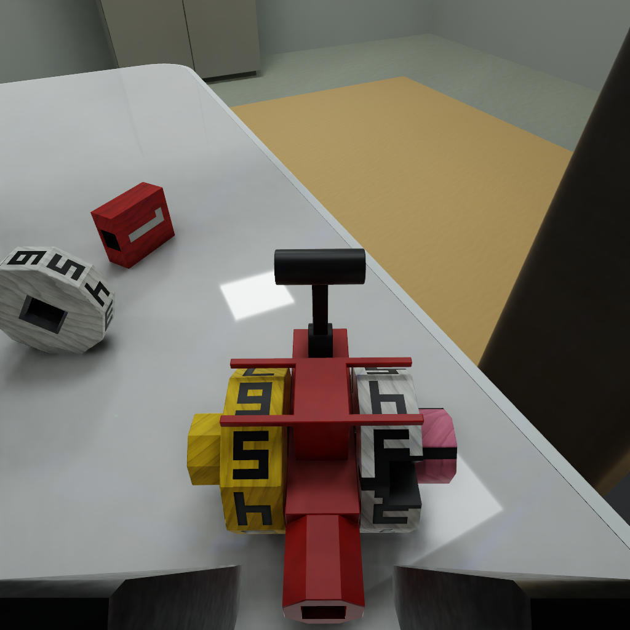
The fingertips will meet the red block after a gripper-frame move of 0.126 meters to the left, 0.161 meters up and 0.146 meters forward.
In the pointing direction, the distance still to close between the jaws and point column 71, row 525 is 0.051 meters.
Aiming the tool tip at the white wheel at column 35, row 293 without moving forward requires 0.142 meters to the left and 0.101 meters up.
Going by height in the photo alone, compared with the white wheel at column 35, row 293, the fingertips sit lower.
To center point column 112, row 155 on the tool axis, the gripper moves 0.204 meters to the left and 0.277 meters up.
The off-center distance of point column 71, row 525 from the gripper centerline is 0.103 meters to the left.
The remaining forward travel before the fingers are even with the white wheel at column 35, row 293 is 0.079 meters.
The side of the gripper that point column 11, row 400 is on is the left.
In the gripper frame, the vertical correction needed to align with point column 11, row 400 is 0.047 meters up.
